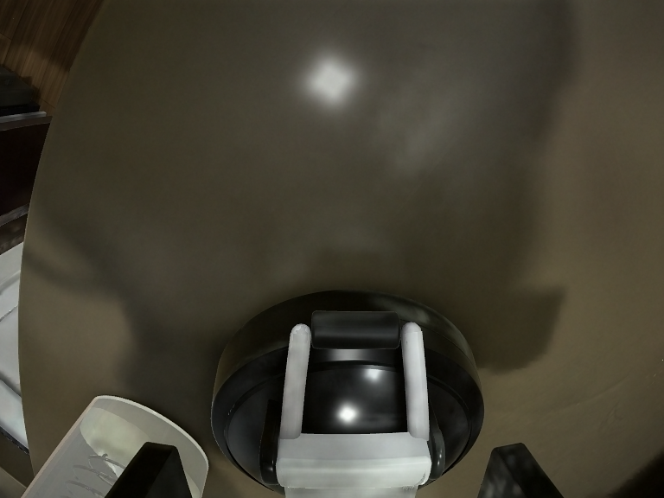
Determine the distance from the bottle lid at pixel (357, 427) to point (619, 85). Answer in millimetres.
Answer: 130 mm
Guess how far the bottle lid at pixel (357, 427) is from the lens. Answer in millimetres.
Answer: 79 mm
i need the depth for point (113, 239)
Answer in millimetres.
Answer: 96 mm
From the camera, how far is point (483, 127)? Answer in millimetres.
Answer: 82 mm
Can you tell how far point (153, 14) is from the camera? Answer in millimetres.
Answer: 70 mm
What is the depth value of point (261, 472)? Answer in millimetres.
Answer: 66 mm
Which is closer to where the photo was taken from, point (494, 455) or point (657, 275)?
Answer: point (494, 455)
